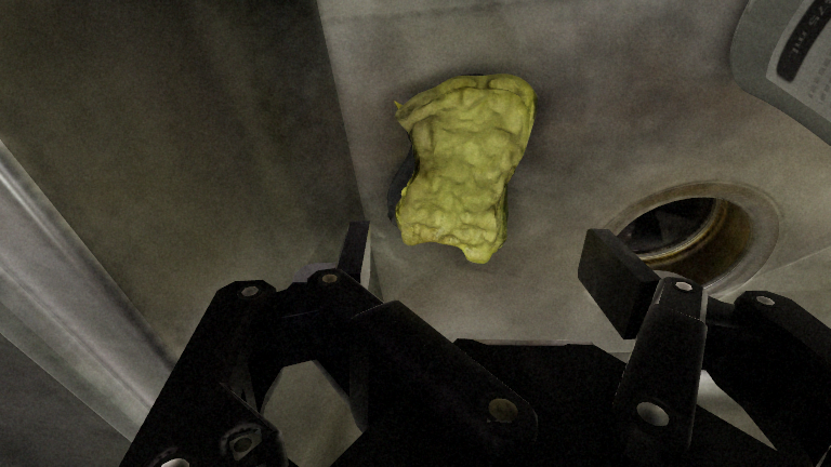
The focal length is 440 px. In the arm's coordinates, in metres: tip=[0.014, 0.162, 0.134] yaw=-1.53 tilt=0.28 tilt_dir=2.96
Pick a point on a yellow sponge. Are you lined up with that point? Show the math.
Yellow sponge: at (486, 149)
Going straight down, the gripper lands at: (466, 161)
Gap right in the image ≈ 0.008 m
Gap up in the image ≈ 0.008 m
Image right, in the arm's axes = (cos(yaw), sin(yaw)) = (cos(-1.53), sin(-1.53)) = (0.041, -0.999)
Image up, in the arm's axes = (-sin(yaw), cos(yaw)) = (0.999, 0.041)
Move = gap right * image right + gap up * image up = 0.008 * (0.041, -0.999) + 0.008 * (0.999, 0.041) = (0.008, -0.008) m
Goal = tip + move = (0.014, 0.162) + (0.008, -0.008) = (0.022, 0.154) m
Length of the move = sqrt(0.008^2 + (-0.008)^2) = 0.011 m
Lined up (within 0.02 m)? 0.011 < 0.02, so yes
